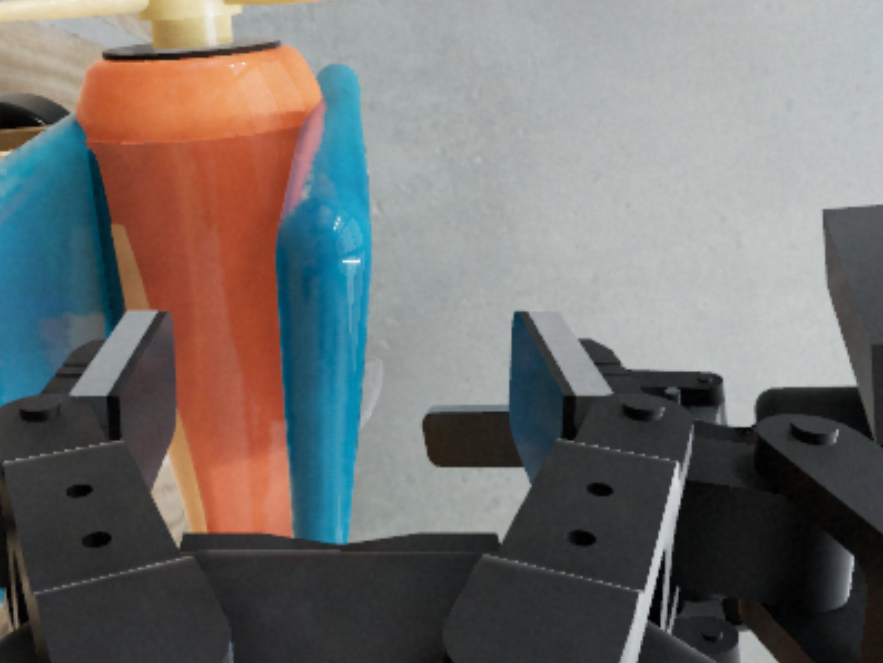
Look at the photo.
### Up or down relative to the camera picture to get the arm pointing at pixel (227,54)? Reply in plain English.
In my own camera frame, to point at pixel (227,54) I have to go up.

### Would the hand remain short of the toy airplane following a 20 cm forward move along its axis? True or false?
false

### gripper pushed 20 cm where it points... still short of pixel (227,54)? True or false?
false

### Relative to my fingertips, how far to the side is the toy airplane (centimetres)? Reply in plain English.
The TCP must translate sideways to align with the toy airplane, by 7.0 cm to the left.

### How far in front of the end effector tip, along its axis, is pixel (846,250) (centimetres)? Reply in plain English.
Counting only the direction the gripper points, pixel (846,250) is ahead of the jaw tips by 10.3 cm.

### Which side of the fingers is pixel (846,250) on, and how far over (centimetres)? Reply in plain English.
The side offset from the fingertips to pixel (846,250) works out to 13.4 cm to the right.

### What side-to-side motion aligns the claw with pixel (227,54) (centimetres)? Reply in plain English.
The left/right gap between the gripper fingers and pixel (227,54) measures 3.3 cm to the left.

